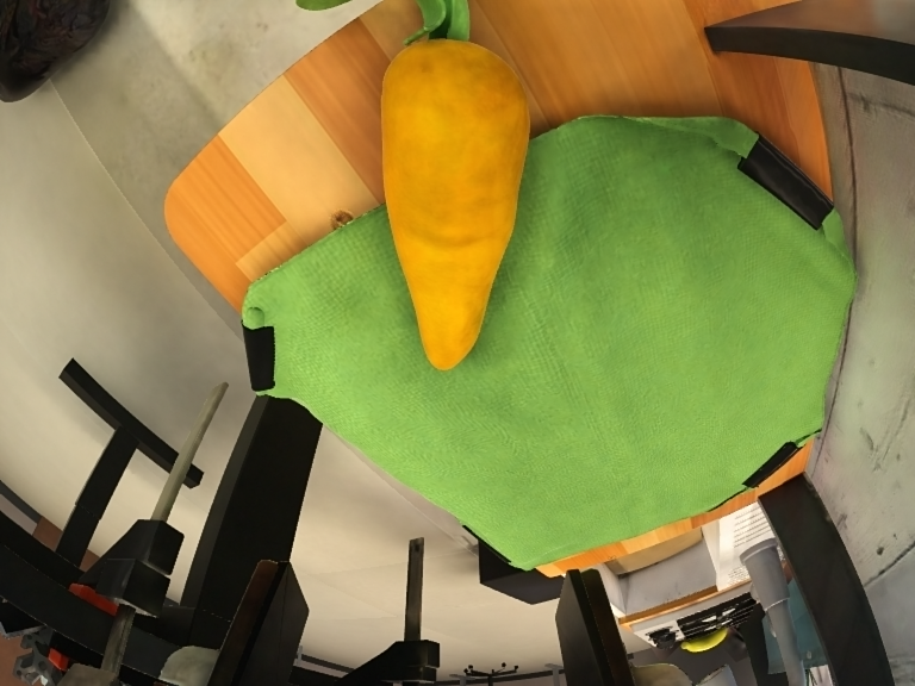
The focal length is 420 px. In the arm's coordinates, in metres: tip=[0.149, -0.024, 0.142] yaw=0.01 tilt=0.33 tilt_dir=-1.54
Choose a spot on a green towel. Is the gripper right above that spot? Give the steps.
Green towel: pixel (598, 310)
Going straight down, the gripper lands at: (437, 366)
Offset right in the image: about 0.061 m
Offset up in the image: about 0.015 m
Image right, in the arm's axes = (cos(yaw), sin(yaw)) = (cos(0.01), sin(0.01)) = (1.000, 0.010)
Image up, in the arm's axes = (-sin(yaw), cos(yaw)) = (-0.010, 1.000)
Move = offset right * image right + offset up * image up = 0.061 * (1.000, 0.010) + 0.015 * (-0.010, 1.000) = (0.061, 0.016) m
New position = tip + move = (0.149, -0.024) + (0.061, 0.016) = (0.210, -0.008) m
Distance to move = sqrt(0.061^2 + 0.016^2) = 0.063 m
Lined up (within 0.02 m)? 0.063 >= 0.02, so no
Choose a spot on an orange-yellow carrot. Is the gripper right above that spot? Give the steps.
Orange-yellow carrot: pixel (467, 154)
Going straight down, the gripper lands at: (437, 366)
Offset right in the image: about 0.010 m
Offset up in the image: about 0.079 m
Image right, in the arm's axes = (cos(yaw), sin(yaw)) = (cos(0.01), sin(0.01)) = (1.000, 0.010)
Image up, in the arm's axes = (-sin(yaw), cos(yaw)) = (-0.010, 1.000)
Move = offset right * image right + offset up * image up = 0.010 * (1.000, 0.010) + 0.079 * (-0.010, 1.000) = (0.009, 0.079) m
New position = tip + move = (0.149, -0.024) + (0.009, 0.079) = (0.158, 0.055) m
Distance to move = sqrt(0.009^2 + 0.079^2) = 0.080 m
Lined up (within 0.02 m)? 0.080 >= 0.02, so no
